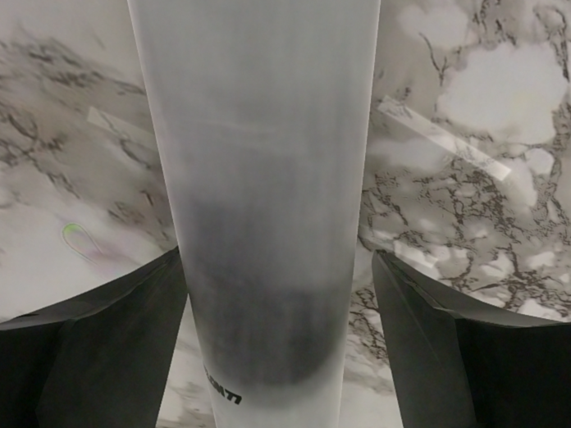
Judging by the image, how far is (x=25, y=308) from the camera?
18.5cm

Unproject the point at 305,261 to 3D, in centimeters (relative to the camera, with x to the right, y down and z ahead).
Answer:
(0.6, 1.4, 9.1)

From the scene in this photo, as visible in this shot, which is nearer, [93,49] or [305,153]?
[305,153]

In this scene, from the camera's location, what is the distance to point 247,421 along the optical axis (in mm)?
126

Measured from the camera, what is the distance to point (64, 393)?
6.7 cm

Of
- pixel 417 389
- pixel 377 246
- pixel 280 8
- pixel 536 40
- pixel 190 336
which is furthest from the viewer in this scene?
pixel 190 336

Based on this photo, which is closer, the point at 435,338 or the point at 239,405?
the point at 435,338

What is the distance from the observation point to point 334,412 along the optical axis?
5.65 inches

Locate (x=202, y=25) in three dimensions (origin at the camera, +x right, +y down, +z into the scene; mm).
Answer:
(-16, -37, 64)

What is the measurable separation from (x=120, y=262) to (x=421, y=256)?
15.9 centimetres

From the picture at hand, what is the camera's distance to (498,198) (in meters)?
0.151

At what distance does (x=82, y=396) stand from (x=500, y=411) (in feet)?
0.287

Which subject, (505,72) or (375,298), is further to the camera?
(375,298)

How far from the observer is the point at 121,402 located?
0.295ft

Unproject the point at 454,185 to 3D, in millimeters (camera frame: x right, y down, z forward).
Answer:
(82, -14, 148)

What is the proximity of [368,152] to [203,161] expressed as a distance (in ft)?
0.286

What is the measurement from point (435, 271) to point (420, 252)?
1.7 centimetres

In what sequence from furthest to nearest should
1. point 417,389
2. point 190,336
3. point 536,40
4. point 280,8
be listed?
1. point 190,336
2. point 536,40
3. point 417,389
4. point 280,8

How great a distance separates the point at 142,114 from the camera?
0.136 metres

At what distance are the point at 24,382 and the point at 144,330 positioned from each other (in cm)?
4.2

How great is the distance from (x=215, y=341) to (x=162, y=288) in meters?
0.027

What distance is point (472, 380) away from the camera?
6.5cm

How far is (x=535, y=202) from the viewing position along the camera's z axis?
15.2 cm
